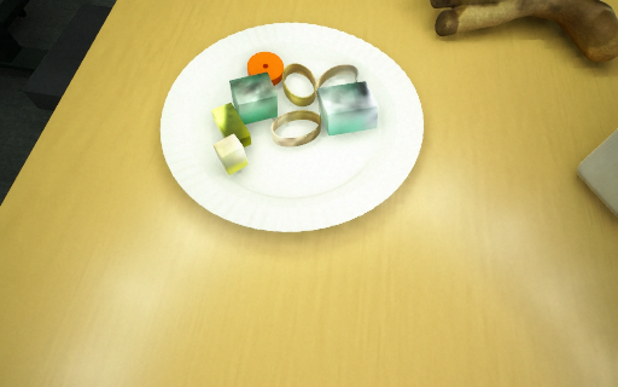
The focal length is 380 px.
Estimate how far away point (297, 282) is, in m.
0.282
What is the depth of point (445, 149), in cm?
33.9
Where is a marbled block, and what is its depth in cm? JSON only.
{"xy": [361, 104], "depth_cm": 32.1}
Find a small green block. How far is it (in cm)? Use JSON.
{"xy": [256, 93], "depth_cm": 32.3}
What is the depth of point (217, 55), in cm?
36.4
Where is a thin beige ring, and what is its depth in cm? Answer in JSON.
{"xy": [283, 119], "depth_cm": 33.8}
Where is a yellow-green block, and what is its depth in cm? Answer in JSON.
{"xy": [228, 113], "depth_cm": 33.1}
